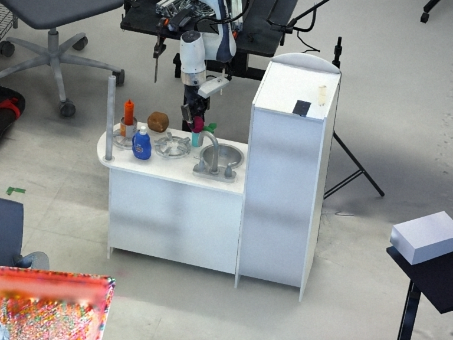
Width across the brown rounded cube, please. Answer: 8cm
